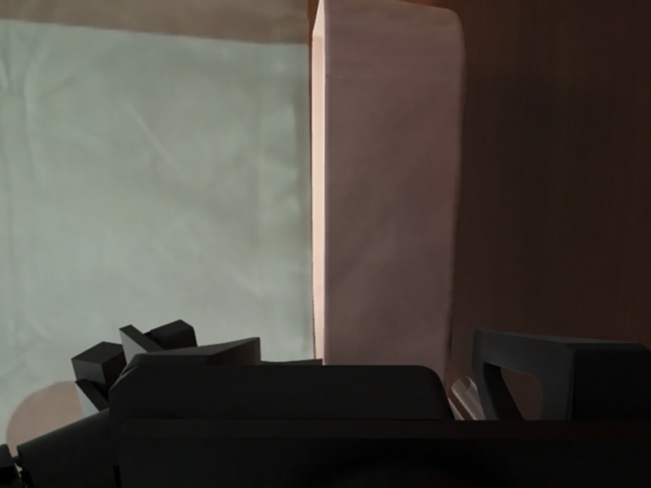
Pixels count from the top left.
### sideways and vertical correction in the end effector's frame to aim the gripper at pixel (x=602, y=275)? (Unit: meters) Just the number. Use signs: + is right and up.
[0.090, 0.020]

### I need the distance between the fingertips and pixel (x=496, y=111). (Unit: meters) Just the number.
0.144

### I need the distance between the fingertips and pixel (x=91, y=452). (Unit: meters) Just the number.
0.113

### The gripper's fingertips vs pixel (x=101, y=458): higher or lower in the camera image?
higher

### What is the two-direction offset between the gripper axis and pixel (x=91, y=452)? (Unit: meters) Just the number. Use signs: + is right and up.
[-0.103, -0.046]

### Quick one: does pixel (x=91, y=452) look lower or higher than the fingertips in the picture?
lower

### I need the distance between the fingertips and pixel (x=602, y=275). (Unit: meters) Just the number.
0.095

